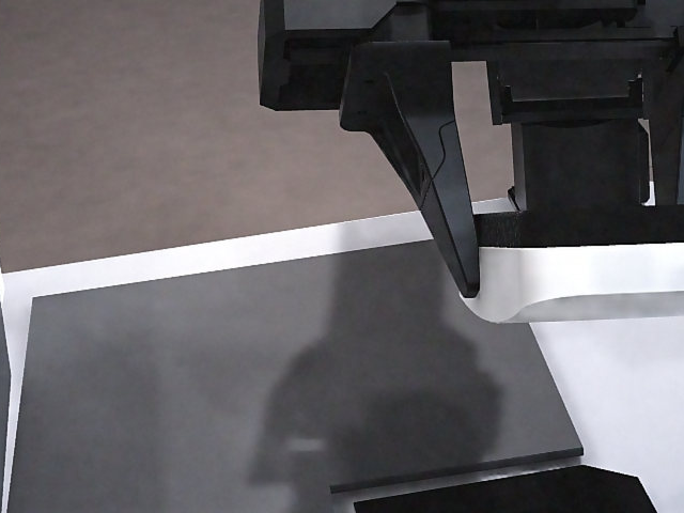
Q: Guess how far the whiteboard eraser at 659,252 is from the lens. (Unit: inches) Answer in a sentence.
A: The whiteboard eraser at 659,252 has a depth from the camera of 17.9 in.
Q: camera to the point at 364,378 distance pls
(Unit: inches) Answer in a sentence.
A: The distance between the lens and the point at 364,378 is 32.3 in.
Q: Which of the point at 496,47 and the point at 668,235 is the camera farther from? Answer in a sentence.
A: Between the point at 496,47 and the point at 668,235, the greater distance from the camera belongs to the point at 496,47.
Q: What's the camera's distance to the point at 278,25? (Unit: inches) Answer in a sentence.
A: In this image, the depth of the point at 278,25 is roughly 20.6 in.
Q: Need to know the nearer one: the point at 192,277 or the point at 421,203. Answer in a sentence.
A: Of the point at 421,203 and the point at 192,277, the one nearer the lens is the point at 421,203.
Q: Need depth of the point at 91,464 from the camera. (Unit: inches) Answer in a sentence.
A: The point at 91,464 appears at a camera distance of 30.7 in.
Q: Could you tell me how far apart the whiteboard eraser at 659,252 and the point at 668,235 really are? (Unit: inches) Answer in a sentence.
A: Going straight from the whiteboard eraser at 659,252 to the point at 668,235 covers 0.2 in.
